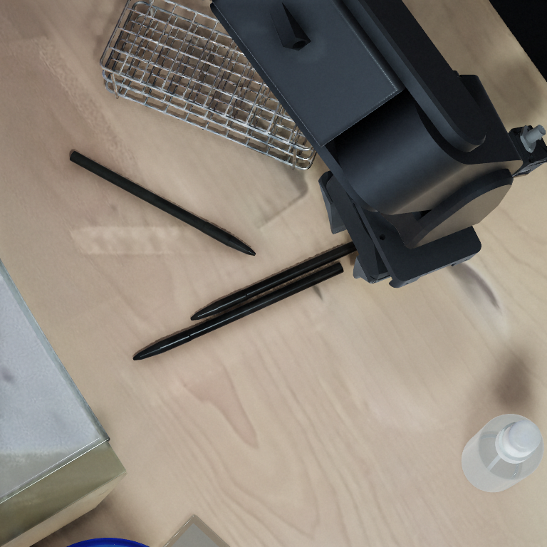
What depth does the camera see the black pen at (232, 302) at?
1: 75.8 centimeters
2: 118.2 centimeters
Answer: 2
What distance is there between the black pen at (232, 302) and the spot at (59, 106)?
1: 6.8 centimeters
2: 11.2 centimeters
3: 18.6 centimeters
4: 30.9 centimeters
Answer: 3
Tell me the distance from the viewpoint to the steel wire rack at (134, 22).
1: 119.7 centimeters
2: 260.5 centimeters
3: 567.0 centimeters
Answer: 1
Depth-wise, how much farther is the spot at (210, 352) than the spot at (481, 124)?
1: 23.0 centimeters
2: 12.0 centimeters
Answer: 1
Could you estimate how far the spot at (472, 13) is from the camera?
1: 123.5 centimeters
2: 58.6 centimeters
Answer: 1
